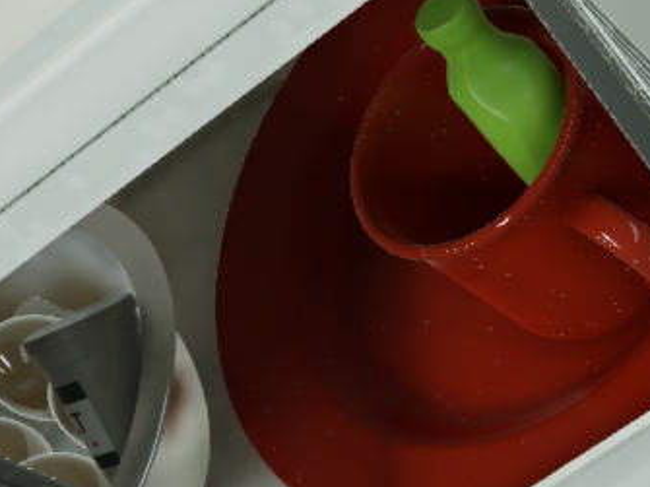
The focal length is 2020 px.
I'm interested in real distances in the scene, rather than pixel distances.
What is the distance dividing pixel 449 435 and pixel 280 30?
0.892 ft

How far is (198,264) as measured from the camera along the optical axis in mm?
819

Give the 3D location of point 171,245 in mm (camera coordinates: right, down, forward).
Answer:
(-62, 1, 835)

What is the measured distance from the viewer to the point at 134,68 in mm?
431

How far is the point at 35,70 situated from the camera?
43.0 centimetres

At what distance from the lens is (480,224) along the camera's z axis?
27.34 inches

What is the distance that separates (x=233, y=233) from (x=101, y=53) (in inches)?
13.87

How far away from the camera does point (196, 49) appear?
43.0 cm

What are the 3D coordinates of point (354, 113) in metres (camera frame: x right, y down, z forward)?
(0.011, -0.050, 0.774)

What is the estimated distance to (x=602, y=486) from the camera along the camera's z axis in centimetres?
59.4

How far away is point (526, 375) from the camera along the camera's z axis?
678mm

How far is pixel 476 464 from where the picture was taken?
0.652m
